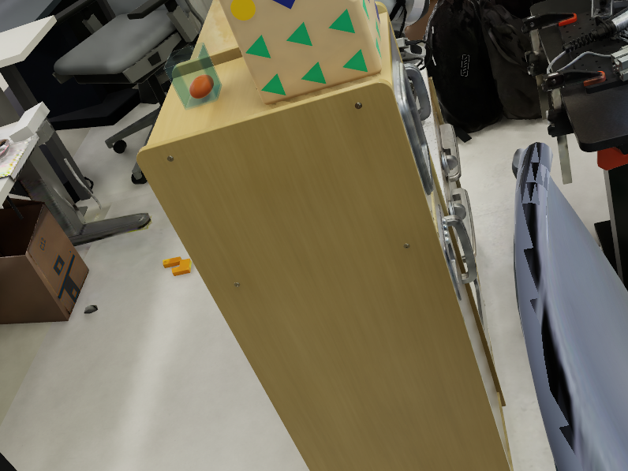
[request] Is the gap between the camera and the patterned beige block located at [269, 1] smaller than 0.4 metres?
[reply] No
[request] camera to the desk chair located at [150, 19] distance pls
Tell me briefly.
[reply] 3.25 metres from the camera.
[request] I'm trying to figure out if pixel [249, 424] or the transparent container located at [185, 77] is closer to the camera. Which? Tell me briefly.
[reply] The transparent container located at [185, 77] sits closer.
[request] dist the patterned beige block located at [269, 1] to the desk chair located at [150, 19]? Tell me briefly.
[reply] Close to 2.37 metres.
